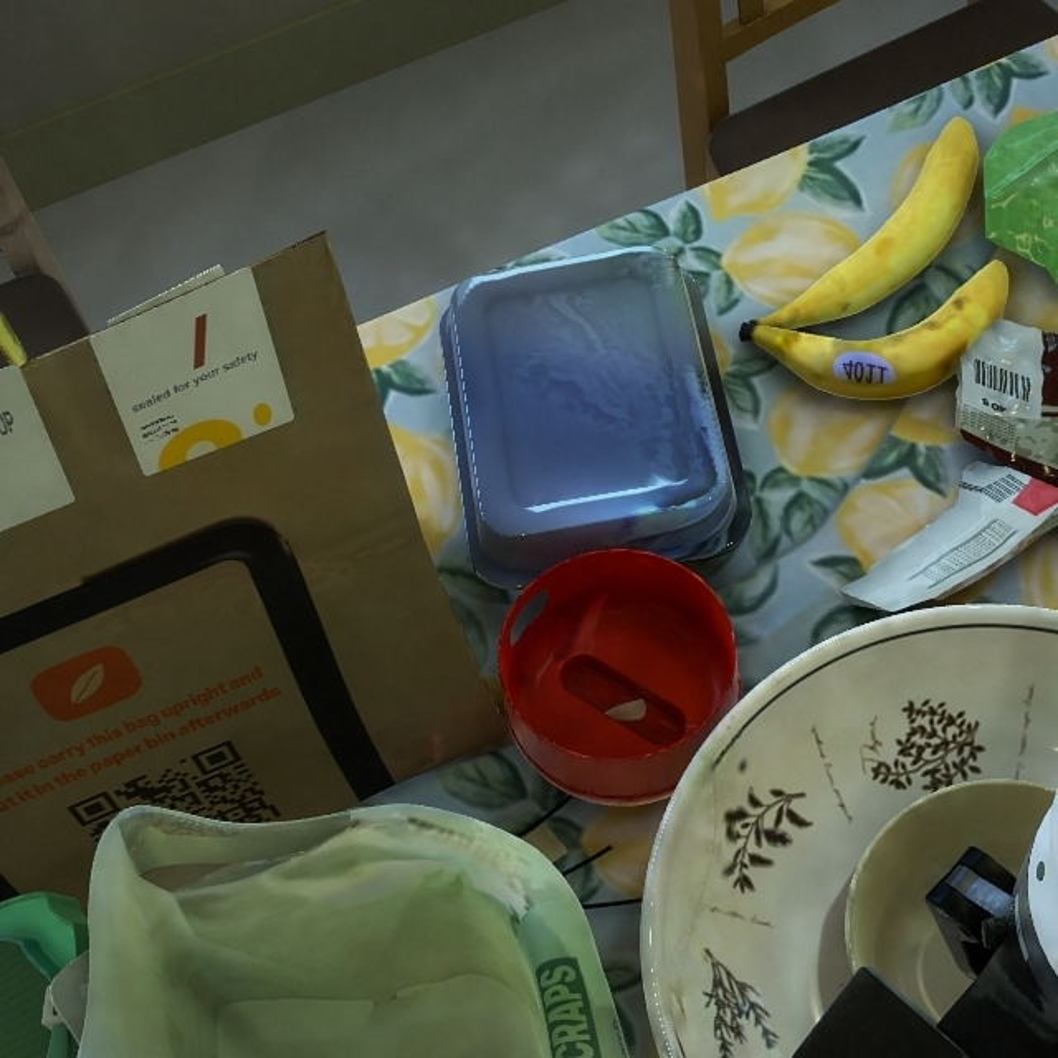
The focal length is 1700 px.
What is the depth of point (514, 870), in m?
0.647
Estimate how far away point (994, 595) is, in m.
0.912
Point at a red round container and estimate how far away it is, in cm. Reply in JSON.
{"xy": [607, 602], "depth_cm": 91.1}
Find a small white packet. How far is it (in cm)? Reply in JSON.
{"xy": [997, 526], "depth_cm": 91.0}
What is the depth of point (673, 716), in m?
0.889
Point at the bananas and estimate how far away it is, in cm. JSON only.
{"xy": [936, 190], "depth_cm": 101.9}
